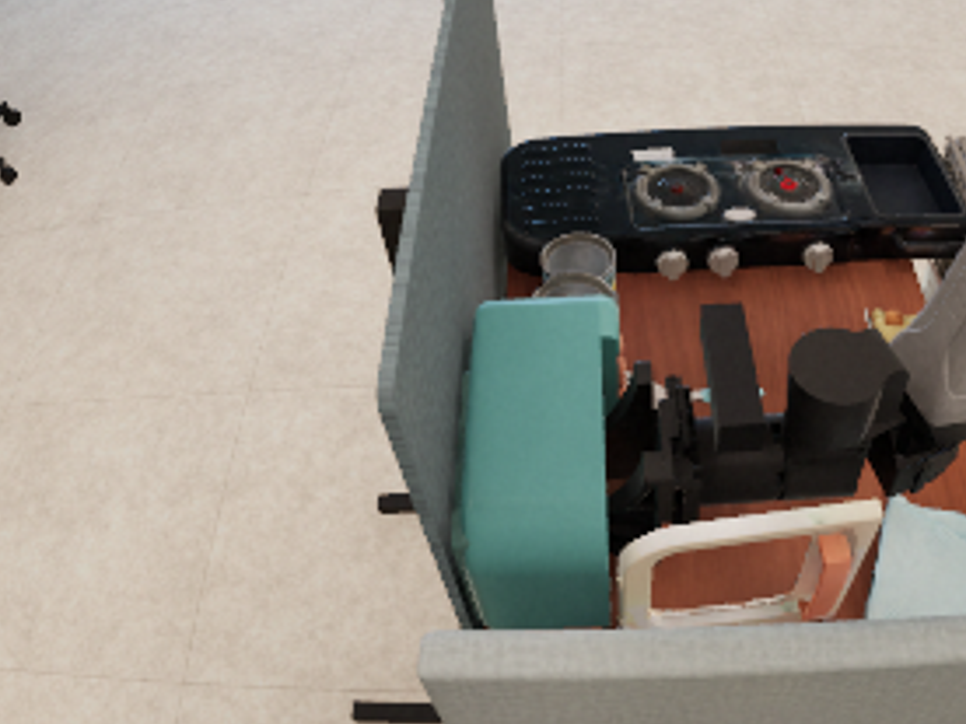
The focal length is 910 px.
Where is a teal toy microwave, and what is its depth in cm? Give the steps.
Pixel: (526, 407)
Opposite edges: (459, 456), (605, 465)
Size in the image = √((605 − 459)² + (465 − 456)²) = 146 px
Actual size ≈ 9.0 cm
Distance = focal length × actual size ÷ size in the image = 910 × 9.0 ÷ 146 = 56.1 cm
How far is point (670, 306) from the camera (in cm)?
82.2
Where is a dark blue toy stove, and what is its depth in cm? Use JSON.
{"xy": [796, 201], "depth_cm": 83.2}
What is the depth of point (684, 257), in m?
0.820
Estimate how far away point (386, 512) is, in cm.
153.0
